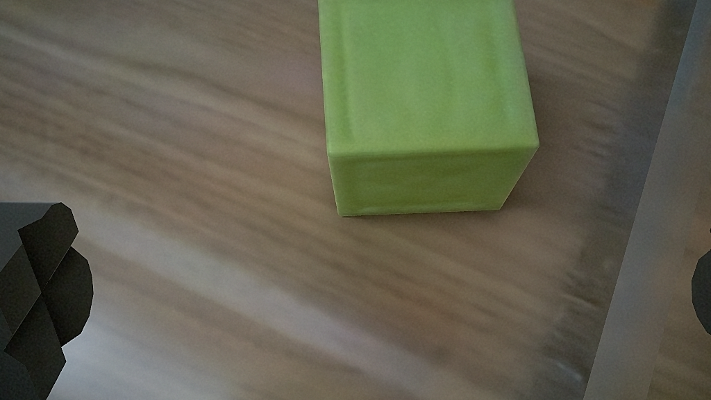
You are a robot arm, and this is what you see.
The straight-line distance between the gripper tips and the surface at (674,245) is 16.3 centimeters.
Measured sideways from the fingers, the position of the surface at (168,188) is 7.1 centimeters to the left.
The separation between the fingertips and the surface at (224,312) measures 13.8 centimeters.
